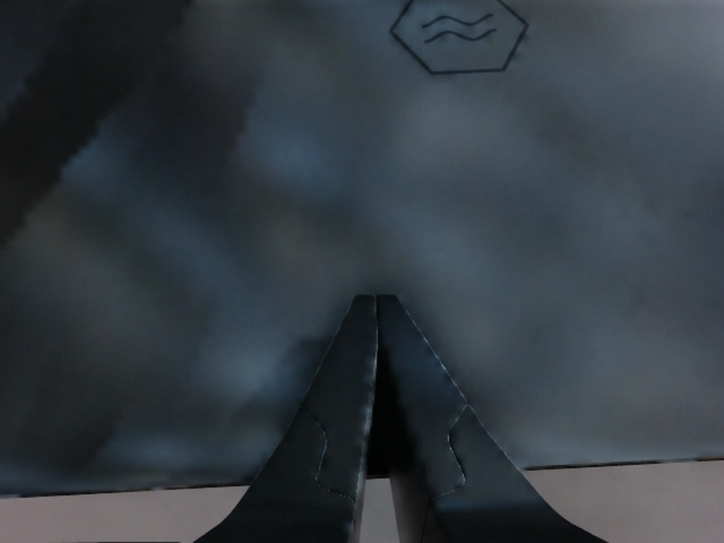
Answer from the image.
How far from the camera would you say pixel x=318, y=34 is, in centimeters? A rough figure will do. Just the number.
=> 18
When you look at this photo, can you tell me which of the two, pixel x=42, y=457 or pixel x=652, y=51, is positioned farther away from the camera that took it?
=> pixel x=652, y=51
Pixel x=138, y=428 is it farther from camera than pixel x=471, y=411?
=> Yes
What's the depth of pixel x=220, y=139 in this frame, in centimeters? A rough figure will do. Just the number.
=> 16
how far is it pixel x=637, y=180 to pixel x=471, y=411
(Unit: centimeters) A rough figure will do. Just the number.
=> 9
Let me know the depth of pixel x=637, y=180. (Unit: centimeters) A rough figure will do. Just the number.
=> 15
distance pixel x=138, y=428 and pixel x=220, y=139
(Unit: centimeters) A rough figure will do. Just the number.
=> 8
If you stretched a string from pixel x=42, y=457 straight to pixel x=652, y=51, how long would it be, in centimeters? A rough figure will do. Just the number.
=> 19
